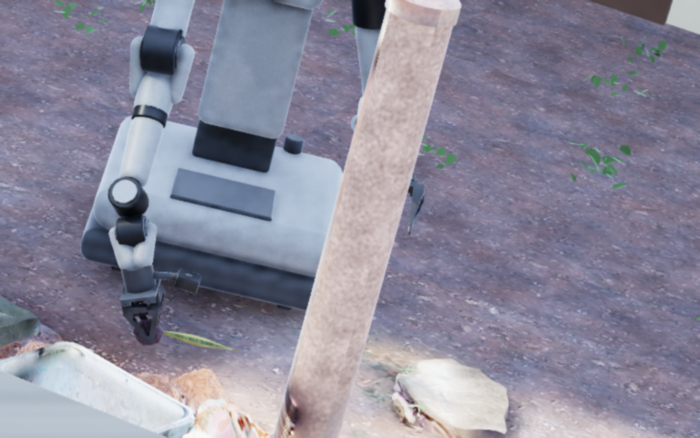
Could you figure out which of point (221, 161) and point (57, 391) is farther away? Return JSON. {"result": "point (221, 161)"}
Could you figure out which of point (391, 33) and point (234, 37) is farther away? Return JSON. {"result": "point (234, 37)"}
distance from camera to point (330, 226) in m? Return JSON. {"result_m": 3.70}
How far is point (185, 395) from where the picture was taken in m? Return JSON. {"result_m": 4.10}
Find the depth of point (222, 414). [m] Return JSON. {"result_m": 3.96}
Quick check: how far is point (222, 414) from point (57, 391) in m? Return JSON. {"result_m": 0.30}
